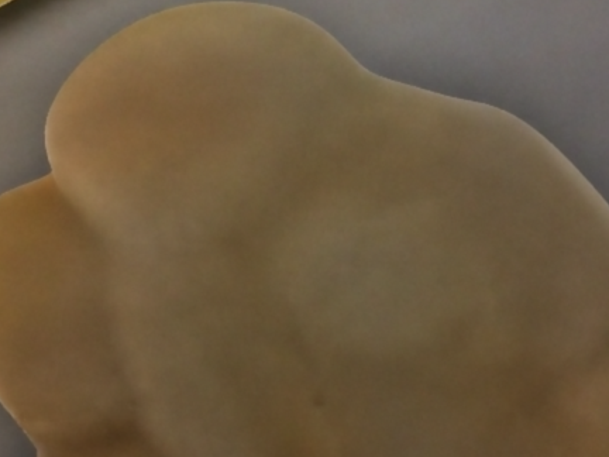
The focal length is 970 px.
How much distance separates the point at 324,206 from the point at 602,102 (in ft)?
0.203

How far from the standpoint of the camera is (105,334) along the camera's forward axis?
0.397 ft

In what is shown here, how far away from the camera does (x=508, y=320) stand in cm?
11.5

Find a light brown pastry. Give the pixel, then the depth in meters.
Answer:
(457, 327), 0.116 meters

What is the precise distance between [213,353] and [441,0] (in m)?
0.068

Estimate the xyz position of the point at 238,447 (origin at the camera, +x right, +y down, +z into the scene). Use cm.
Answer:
(-0.8, 2.8, 12.1)

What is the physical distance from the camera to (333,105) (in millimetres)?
112

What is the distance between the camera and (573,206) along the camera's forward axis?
11.5cm

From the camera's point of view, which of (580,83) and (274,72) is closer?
(274,72)

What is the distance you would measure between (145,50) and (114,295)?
0.030 m

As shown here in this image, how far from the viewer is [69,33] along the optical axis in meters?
0.149

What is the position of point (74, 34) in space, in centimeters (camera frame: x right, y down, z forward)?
(-3.5, -3.0, 14.9)

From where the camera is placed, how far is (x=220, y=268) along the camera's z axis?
0.381ft

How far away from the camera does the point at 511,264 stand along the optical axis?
114 mm

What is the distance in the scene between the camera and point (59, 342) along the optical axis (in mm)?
120

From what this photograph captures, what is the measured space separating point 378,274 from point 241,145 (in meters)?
0.022

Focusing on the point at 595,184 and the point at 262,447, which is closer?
the point at 262,447
